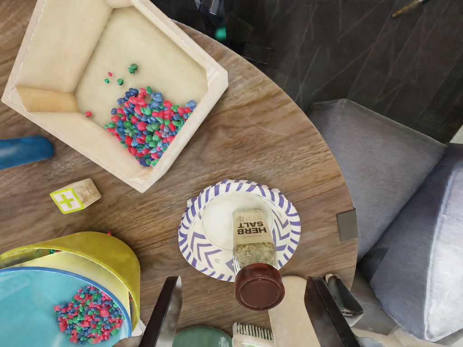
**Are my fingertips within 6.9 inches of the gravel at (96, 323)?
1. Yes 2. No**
2. No

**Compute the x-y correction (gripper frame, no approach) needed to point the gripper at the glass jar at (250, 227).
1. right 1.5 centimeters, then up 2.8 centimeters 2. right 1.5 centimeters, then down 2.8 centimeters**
2. right 1.5 centimeters, then down 2.8 centimeters

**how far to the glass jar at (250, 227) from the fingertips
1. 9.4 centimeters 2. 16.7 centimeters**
1. 9.4 centimeters

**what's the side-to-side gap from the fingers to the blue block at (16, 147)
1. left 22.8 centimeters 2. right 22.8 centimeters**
1. left 22.8 centimeters

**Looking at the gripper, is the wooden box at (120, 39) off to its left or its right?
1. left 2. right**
1. left

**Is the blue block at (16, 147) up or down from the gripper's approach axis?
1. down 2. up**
2. up

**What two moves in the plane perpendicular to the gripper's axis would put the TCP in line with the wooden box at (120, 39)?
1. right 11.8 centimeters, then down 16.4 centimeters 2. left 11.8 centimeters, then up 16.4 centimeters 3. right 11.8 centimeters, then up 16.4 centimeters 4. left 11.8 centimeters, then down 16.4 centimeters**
2. left 11.8 centimeters, then up 16.4 centimeters

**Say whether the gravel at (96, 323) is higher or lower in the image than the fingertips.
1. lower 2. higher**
1. lower

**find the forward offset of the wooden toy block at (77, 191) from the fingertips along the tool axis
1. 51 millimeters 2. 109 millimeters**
2. 109 millimeters

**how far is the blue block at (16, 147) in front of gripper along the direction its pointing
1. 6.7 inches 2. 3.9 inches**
2. 3.9 inches

